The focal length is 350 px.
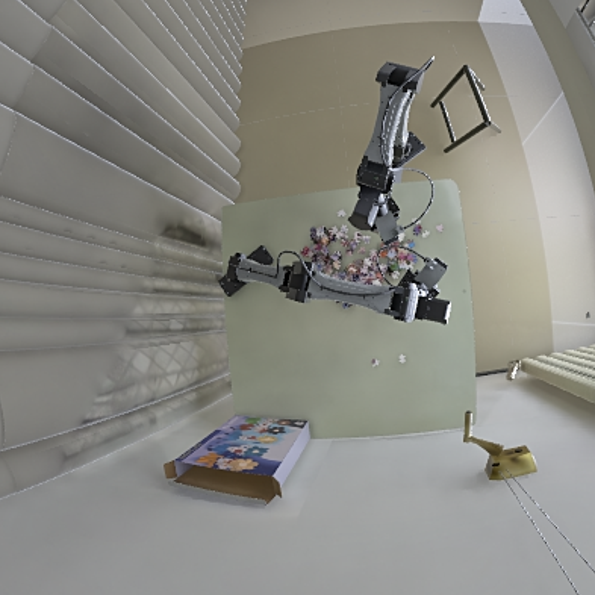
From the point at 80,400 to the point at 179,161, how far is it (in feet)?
3.423

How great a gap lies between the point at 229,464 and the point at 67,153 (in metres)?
0.888

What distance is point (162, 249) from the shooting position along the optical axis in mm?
1246

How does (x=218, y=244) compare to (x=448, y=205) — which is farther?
(x=218, y=244)

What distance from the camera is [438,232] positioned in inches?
38.83

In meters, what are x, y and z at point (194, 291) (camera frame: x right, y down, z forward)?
(-0.449, -0.022, 1.462)

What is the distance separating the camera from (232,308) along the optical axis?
3.753 ft

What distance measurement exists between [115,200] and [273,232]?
52.2cm

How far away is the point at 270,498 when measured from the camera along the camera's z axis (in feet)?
2.244

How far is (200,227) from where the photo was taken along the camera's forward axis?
57.37 inches

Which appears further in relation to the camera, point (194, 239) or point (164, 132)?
point (194, 239)

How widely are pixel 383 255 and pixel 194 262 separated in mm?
859

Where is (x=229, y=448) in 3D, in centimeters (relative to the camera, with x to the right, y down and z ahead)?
(-18.6, 40.3, 85.1)

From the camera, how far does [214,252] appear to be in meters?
1.639

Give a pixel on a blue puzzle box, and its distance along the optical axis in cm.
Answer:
(217, 465), 74.9 cm

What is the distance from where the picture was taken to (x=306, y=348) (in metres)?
1.079

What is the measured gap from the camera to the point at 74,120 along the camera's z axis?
737 millimetres

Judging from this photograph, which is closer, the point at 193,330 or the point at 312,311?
the point at 312,311
